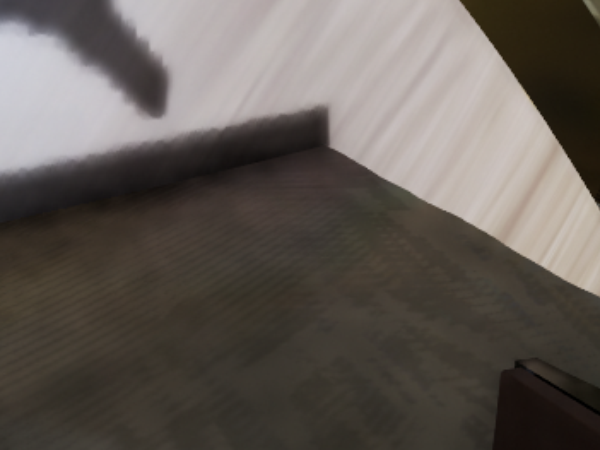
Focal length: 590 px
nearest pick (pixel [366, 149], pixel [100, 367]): pixel [100, 367]
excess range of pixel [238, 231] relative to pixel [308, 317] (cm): 3.3
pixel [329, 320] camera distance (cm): 13.2
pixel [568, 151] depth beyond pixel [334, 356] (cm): 58.4
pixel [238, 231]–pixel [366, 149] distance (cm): 9.2
